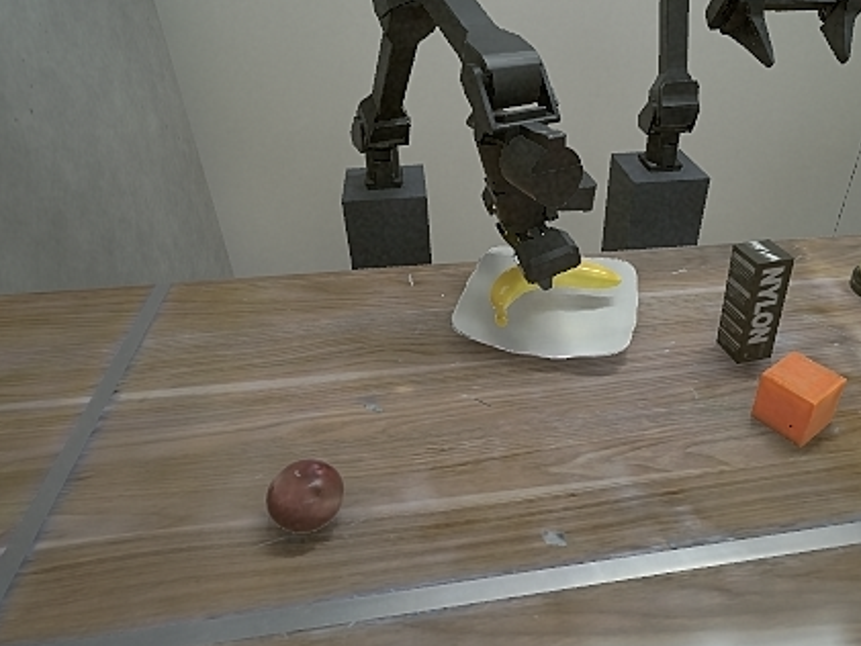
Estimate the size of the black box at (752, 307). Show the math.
Actual span ≈ 13.8 cm
Edges: (741, 363), (766, 239)
Span in pixels = √((766 − 741)² + (363 − 239)²) = 126 px
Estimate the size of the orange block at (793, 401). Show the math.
Actual span ≈ 7.7 cm
Edges: (777, 432), (815, 362)
Span in pixels = √((815 − 777)² + (432 − 362)²) = 80 px
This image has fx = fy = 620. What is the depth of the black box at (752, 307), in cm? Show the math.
Depth = focal length × actual span ÷ span in pixels = 620 × 13.8 ÷ 126 = 67.9 cm
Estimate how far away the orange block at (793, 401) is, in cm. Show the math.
Depth = focal length × actual span ÷ span in pixels = 620 × 7.7 ÷ 80 = 59.7 cm
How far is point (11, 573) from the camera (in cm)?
47.4
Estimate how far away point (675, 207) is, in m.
1.121
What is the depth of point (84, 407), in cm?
62.2
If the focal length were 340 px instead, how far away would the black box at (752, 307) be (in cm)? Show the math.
Depth = focal length × actual span ÷ span in pixels = 340 × 13.8 ÷ 126 = 37.2 cm
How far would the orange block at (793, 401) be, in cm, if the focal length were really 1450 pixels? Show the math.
Depth = focal length × actual span ÷ span in pixels = 1450 × 7.7 ÷ 80 = 139.6 cm
